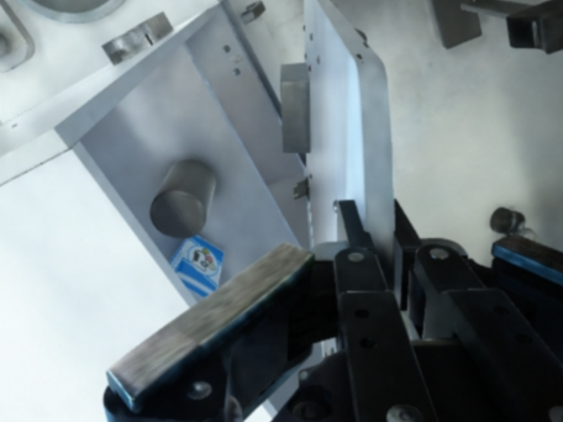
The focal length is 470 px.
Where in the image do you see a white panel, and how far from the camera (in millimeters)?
[345, 144], 189 millimeters

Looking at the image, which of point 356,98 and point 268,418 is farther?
point 268,418

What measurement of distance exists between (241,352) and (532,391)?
5.5 cm

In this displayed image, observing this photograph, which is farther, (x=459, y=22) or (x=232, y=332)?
(x=459, y=22)

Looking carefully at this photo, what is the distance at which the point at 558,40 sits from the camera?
0.942 feet

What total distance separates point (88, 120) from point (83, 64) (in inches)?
15.25

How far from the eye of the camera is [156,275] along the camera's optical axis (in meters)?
0.199

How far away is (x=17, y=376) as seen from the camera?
0.754 ft

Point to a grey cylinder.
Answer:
(169,214)

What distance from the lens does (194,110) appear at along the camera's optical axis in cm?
38.7

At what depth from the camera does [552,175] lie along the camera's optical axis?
3.544 ft

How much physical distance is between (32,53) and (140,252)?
1.417ft

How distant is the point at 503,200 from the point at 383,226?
3.544 feet

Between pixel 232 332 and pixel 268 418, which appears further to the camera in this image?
pixel 268 418

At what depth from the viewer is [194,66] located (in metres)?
0.369

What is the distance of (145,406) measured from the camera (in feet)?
0.270

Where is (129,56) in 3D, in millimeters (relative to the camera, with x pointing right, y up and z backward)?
(-126, 128, -384)

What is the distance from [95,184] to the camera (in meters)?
0.178

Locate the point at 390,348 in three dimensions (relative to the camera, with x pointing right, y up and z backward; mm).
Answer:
(20, -25, -89)
